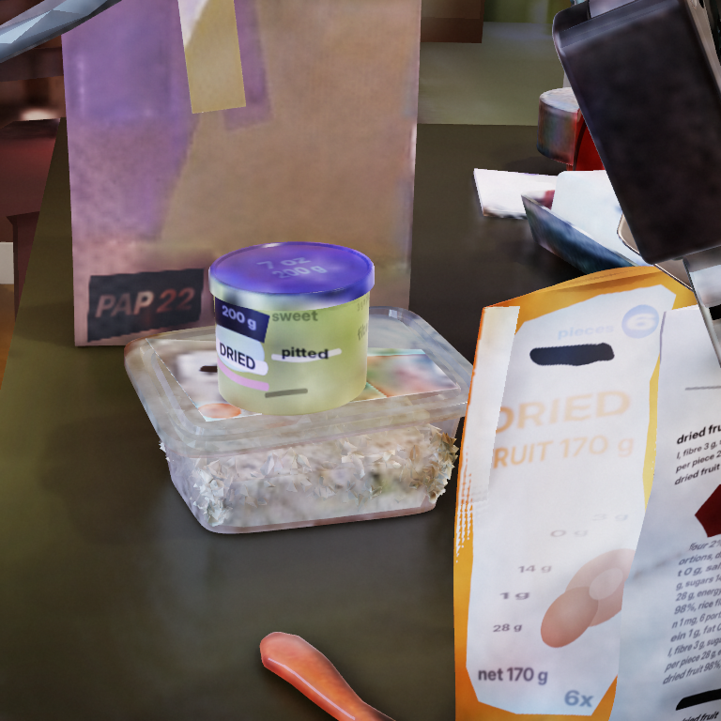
What is the depth value of the orange plastic knife @ [324, 685]? 25.6 inches
which one is more distant the surface at [149, 161] or the green dried fruit tub @ [301, 376] the surface at [149, 161]
Let me know whether the clear food container @ [193, 400] is farther from the camera than 10 inches. (Y/N) Y
